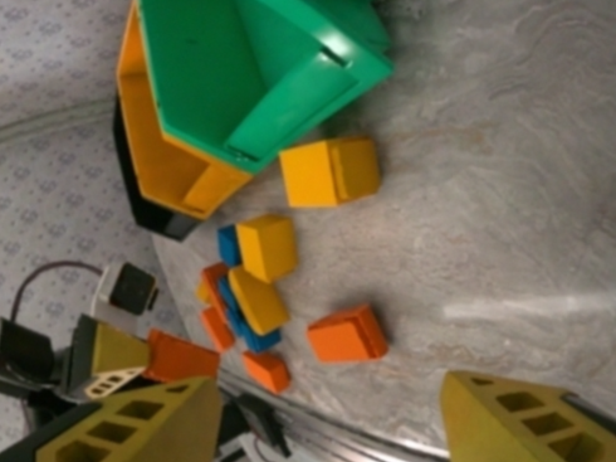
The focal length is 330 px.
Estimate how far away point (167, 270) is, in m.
0.661
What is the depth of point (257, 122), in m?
0.160
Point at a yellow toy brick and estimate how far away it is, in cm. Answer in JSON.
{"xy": [326, 174], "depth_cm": 15.3}
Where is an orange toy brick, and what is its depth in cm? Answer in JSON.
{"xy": [162, 364], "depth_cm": 18.6}
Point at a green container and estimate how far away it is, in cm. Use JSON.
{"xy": [309, 27], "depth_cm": 9.8}
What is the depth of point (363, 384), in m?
0.246
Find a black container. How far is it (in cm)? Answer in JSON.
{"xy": [150, 218], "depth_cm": 36.8}
